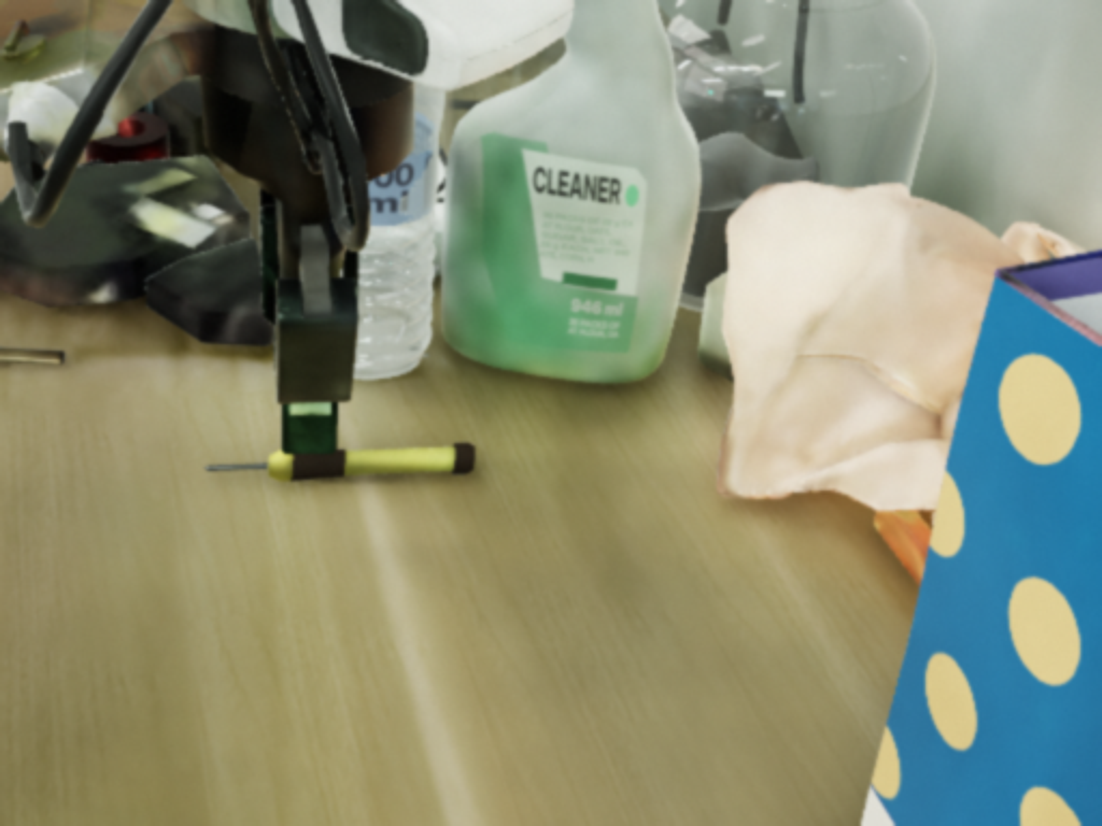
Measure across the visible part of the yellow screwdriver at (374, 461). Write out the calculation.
Real size ~ 11.5 cm
Edge pixels: (204, 468), (475, 458)
Size in the image = sqrt((475 - 204)**2 + (468 - 458)**2) = 271 px
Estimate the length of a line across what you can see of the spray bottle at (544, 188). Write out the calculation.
Real size ~ 11.6 cm
Edge pixels: (445, 185), (699, 194)
Size in the image = sqrt((699 - 445)**2 + (194 - 185)**2) = 254 px
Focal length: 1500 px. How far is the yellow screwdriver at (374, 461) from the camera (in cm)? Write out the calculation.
Distance from the camera = focal length * real size / size in the image = 1500 * 11.5 / 271 = 63.7 cm
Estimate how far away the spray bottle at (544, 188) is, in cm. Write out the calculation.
Distance from the camera = focal length * real size / size in the image = 1500 * 11.6 / 254 = 68.5 cm
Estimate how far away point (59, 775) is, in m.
0.51
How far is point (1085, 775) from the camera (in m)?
0.38
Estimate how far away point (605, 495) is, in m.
0.66
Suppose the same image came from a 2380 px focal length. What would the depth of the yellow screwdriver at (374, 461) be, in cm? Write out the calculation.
Distance from the camera = focal length * real size / size in the image = 2380 * 11.5 / 271 = 101.0 cm
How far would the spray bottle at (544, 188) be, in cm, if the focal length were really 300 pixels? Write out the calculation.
Distance from the camera = focal length * real size / size in the image = 300 * 11.6 / 254 = 13.7 cm
